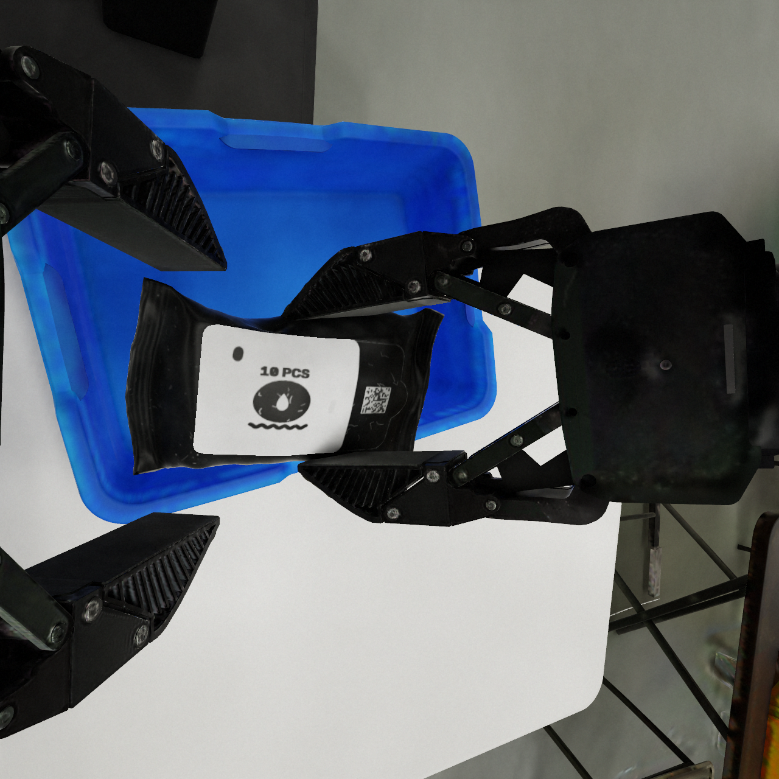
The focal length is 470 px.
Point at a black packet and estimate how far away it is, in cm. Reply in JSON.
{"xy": [185, 391], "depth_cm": 17.6}
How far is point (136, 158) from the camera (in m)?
0.12
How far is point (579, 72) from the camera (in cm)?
160.0
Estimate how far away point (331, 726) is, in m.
0.46
